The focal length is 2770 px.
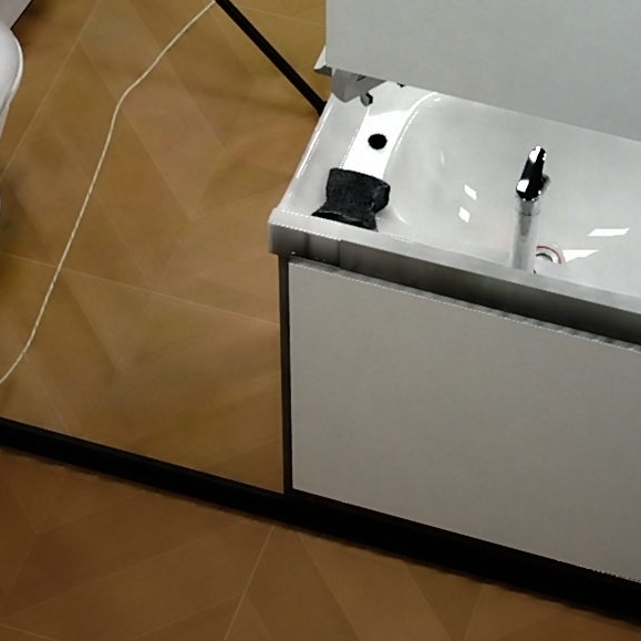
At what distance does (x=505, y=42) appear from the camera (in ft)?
12.919

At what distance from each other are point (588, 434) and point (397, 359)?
33.7 centimetres

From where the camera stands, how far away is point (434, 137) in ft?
15.402

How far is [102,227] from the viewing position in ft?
18.100

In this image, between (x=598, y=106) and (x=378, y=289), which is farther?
(x=378, y=289)

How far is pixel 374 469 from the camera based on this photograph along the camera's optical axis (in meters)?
4.830

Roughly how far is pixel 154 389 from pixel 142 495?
0.813 feet

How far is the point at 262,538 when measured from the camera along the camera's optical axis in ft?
16.546

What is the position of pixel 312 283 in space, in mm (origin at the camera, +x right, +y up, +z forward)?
(-13, 59, 4494)

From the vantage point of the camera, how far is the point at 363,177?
4.547 m

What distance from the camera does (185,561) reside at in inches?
197.30

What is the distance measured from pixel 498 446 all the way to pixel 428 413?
0.428 ft

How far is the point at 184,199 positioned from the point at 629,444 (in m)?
1.360

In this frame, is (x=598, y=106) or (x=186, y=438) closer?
(x=598, y=106)

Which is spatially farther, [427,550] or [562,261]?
[427,550]

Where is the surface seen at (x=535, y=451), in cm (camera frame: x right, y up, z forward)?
(36.0, -21.9, 463.8)

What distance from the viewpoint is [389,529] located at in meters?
4.975
